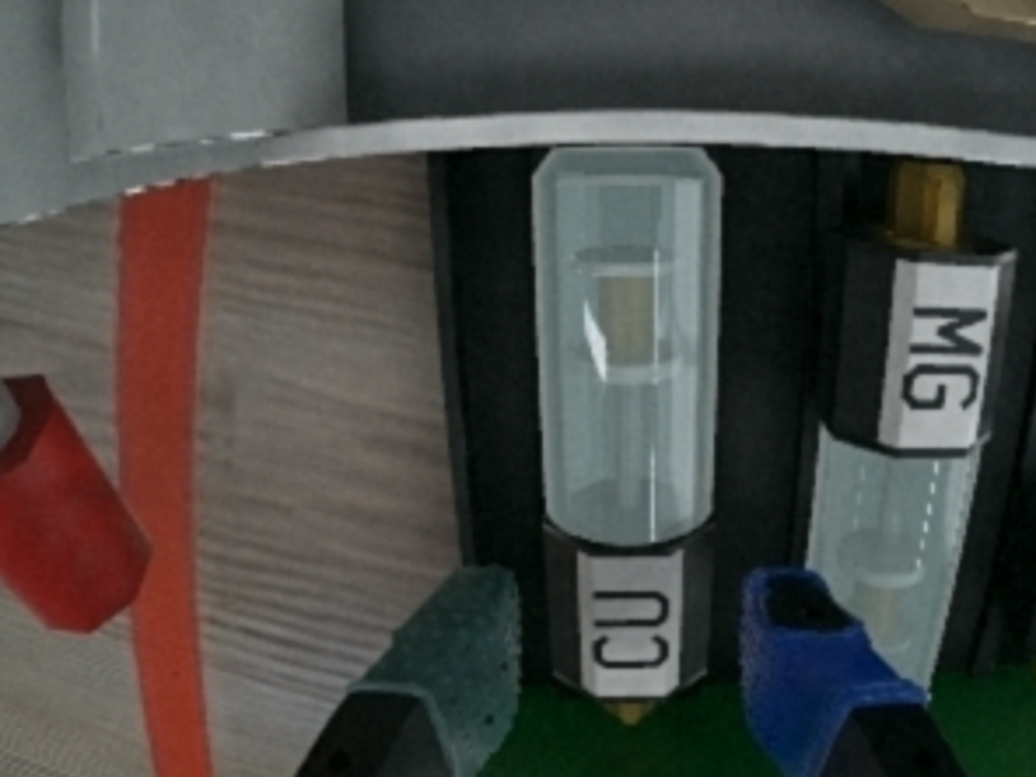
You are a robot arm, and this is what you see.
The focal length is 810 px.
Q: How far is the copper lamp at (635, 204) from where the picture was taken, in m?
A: The z-distance from the camera to the copper lamp at (635, 204) is 0.10 meters.
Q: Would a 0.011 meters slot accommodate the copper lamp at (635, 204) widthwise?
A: Nope.
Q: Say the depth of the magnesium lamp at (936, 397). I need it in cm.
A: The magnesium lamp at (936, 397) sits 11 centimeters from the camera.
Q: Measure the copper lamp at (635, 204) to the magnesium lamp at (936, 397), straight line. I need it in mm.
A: Straight-line distance, the copper lamp at (635, 204) to the magnesium lamp at (936, 397): 52 millimeters.
